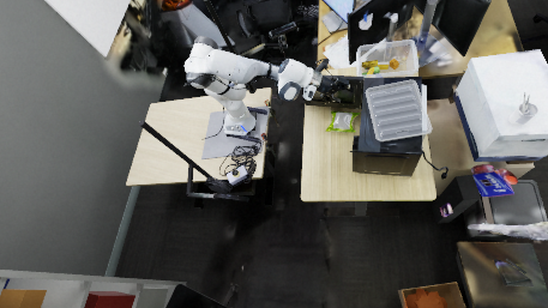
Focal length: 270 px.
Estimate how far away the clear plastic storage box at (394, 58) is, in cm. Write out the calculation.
Physical size ~ 32.7 cm
Edge pixels: (356, 60), (417, 57)
Size in pixels = sqrt((417 - 356)**2 + (60 - 57)**2) = 61 px
Depth = focal length * physical size / size in pixels = 270 * 32.7 / 61 = 144.7 cm
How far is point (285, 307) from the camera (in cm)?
210.4
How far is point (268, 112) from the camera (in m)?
1.867
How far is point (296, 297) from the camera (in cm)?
211.4
